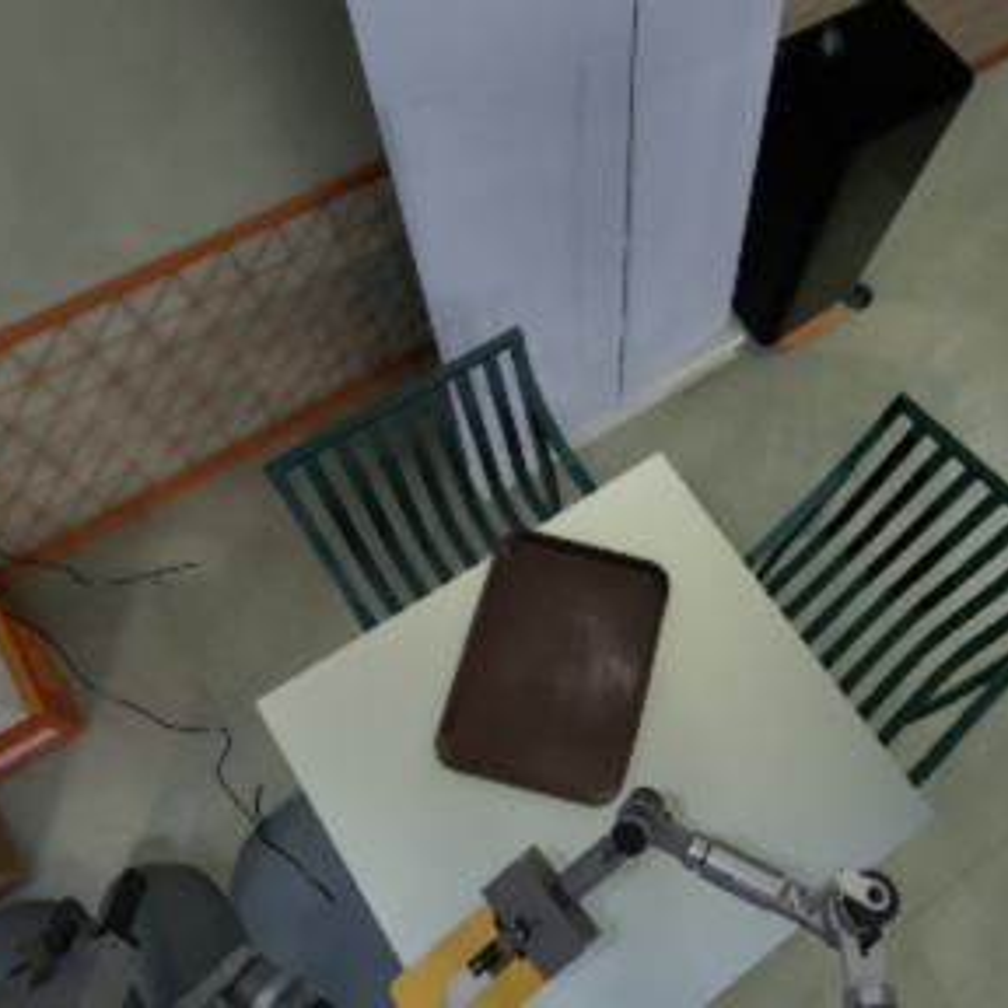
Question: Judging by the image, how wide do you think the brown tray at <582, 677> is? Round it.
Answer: 0.3 m

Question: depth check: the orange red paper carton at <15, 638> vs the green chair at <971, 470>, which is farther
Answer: The orange red paper carton

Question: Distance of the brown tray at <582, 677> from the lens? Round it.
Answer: 1.5 m

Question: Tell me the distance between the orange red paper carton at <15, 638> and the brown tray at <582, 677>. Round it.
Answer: 1.4 m

